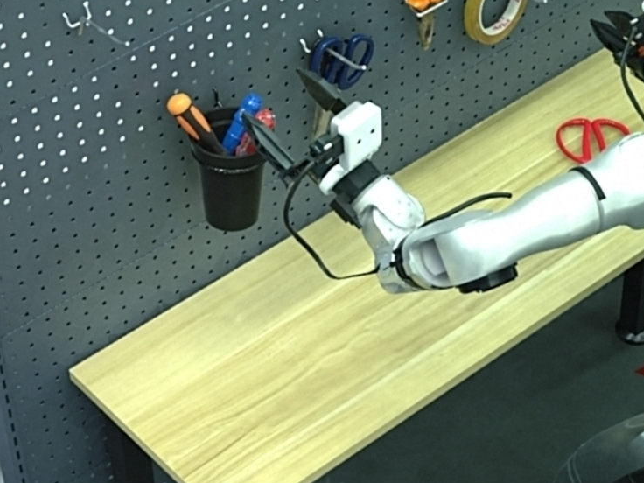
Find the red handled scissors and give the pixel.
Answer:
(587, 128)

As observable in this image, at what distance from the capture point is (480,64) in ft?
8.699

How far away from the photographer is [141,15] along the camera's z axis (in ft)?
7.208

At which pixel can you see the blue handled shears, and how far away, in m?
[354, 41], 2.403 m

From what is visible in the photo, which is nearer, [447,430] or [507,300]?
[507,300]

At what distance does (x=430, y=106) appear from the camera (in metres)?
2.632

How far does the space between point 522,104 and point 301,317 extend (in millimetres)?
465

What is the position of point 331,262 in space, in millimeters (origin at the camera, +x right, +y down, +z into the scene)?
(11, 26, 2549)

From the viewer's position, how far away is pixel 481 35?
256.5 cm

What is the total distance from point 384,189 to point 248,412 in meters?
0.392

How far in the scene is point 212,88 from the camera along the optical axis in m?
2.338

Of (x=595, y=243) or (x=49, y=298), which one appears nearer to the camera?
(x=49, y=298)

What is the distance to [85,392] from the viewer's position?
2.431 m

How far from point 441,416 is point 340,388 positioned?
0.804m

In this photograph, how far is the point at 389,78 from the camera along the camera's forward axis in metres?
2.543

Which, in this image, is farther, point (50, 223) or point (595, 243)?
point (595, 243)

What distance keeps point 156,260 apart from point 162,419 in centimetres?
18.9

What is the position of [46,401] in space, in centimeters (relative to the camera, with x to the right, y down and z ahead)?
(-32.0, 18.6, 245.8)

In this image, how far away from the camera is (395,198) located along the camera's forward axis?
6.947ft
